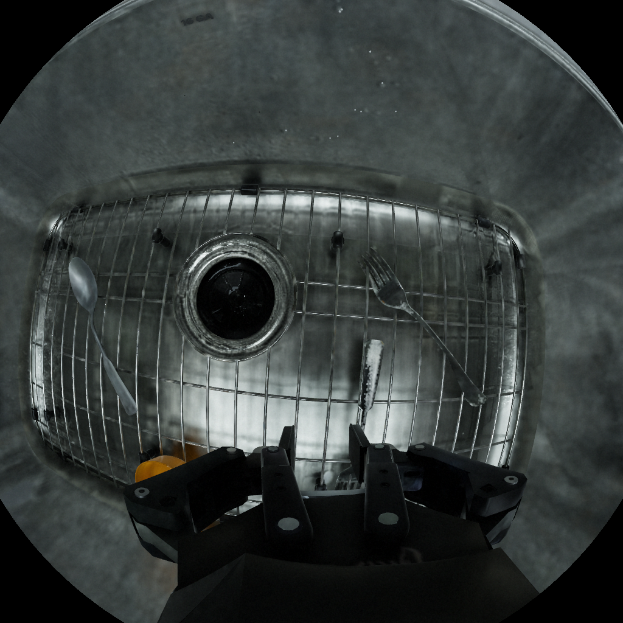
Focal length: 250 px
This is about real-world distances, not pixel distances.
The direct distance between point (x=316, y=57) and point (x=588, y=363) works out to 342 mm.
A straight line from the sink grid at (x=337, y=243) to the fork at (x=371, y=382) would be 126 mm long.
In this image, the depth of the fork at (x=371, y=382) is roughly 205 mm.
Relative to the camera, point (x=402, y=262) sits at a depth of 245 mm.
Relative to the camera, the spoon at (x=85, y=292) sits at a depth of 203 mm.
